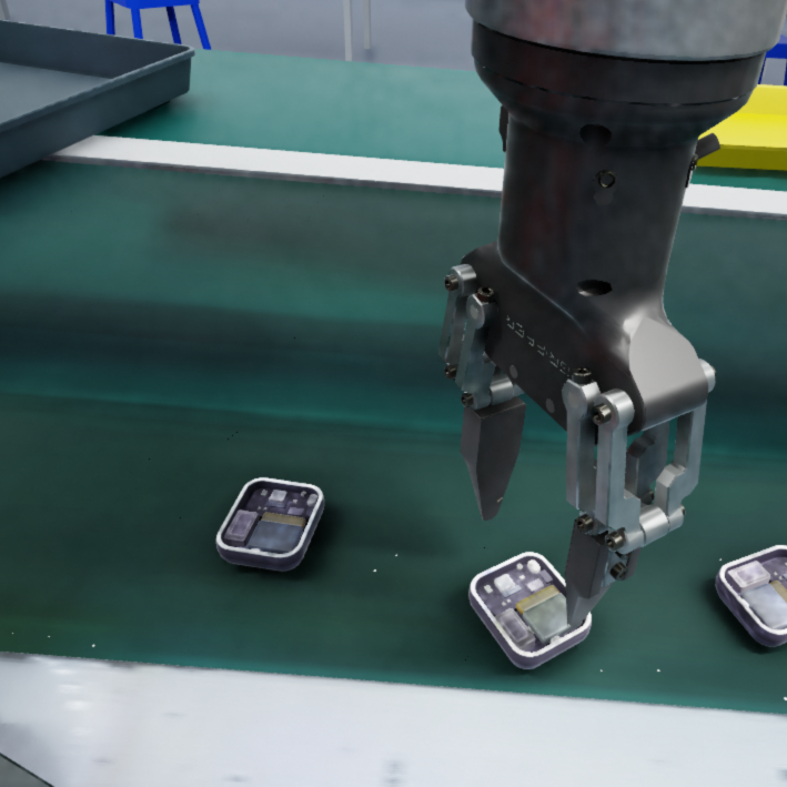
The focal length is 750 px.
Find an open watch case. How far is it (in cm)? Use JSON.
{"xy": [266, 510], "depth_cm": 34.0}
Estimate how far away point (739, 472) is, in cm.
39.8
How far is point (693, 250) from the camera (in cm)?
61.5
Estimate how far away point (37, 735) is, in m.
0.26
